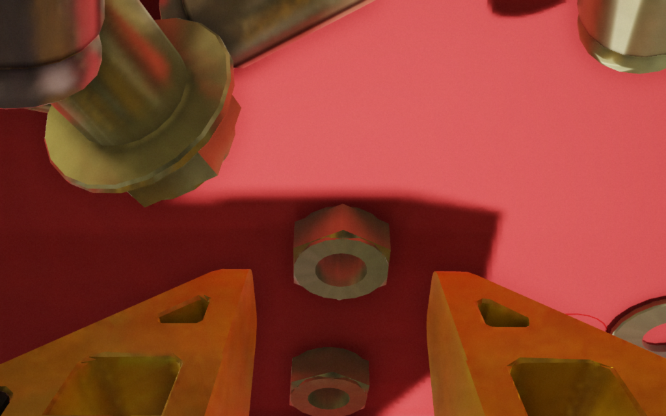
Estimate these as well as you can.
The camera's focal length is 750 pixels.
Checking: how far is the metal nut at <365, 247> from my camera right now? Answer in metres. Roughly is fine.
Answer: Approximately 0.10 metres.
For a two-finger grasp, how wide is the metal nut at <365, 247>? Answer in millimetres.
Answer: 13 millimetres, roughly.
